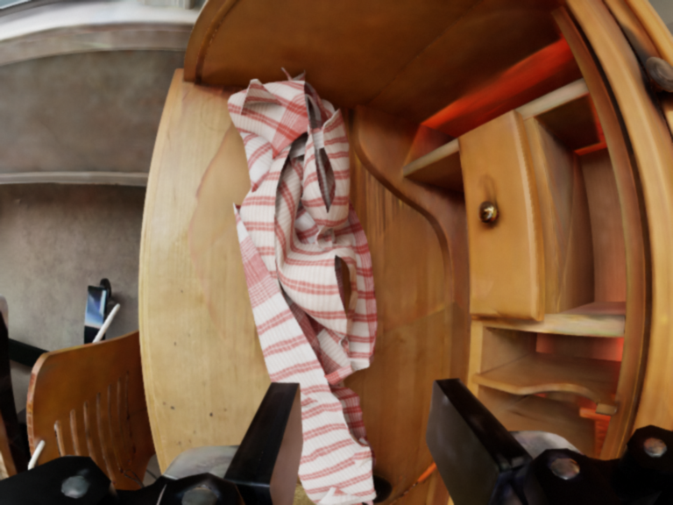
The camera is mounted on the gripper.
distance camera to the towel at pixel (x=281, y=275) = 11 inches
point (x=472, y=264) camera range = 11 inches
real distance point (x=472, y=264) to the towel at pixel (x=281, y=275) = 8 inches
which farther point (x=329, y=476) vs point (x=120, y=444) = point (x=120, y=444)
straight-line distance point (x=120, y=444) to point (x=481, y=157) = 29 inches
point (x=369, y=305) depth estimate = 14 inches
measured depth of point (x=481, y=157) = 11 inches
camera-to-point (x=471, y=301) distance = 11 inches
